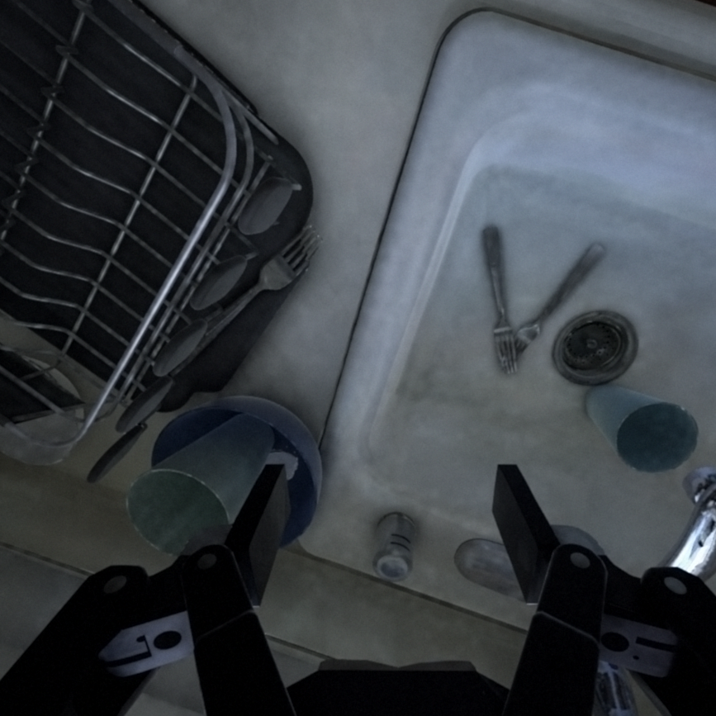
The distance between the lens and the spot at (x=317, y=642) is 40.2 cm.
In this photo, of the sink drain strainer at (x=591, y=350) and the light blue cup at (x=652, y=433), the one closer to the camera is the light blue cup.
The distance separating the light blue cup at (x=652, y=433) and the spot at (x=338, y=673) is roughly 55.4 cm.
